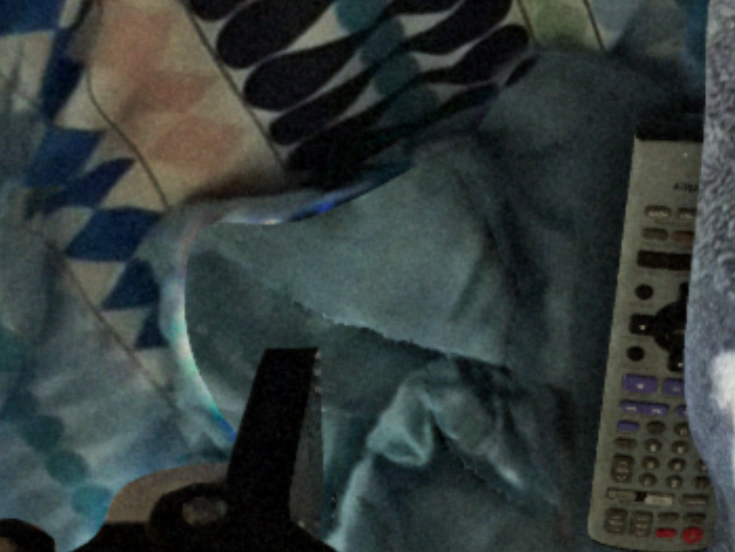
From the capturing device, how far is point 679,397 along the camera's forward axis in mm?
454

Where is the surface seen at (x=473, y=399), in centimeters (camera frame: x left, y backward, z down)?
(-4.1, -47.5, 4.8)

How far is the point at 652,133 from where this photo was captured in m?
0.40

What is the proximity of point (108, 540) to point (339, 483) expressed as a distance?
0.38m

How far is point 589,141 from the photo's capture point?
0.43 meters

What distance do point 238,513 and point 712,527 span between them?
414 millimetres

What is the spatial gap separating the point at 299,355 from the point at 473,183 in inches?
11.47

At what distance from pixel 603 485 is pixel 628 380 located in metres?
0.06

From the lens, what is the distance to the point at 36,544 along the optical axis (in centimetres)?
11.1

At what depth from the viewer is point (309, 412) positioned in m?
0.14

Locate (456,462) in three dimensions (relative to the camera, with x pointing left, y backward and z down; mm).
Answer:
(-36, -493, 74)

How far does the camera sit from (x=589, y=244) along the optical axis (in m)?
0.45

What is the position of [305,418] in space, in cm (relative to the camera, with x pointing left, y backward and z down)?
(0.7, -13.9, 1.6)

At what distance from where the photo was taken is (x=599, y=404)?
486 mm

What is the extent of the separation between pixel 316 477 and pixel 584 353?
1.093 ft

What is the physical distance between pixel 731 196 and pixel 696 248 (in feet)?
0.10

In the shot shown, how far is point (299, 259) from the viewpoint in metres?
0.44

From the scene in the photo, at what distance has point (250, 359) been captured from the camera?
0.46m
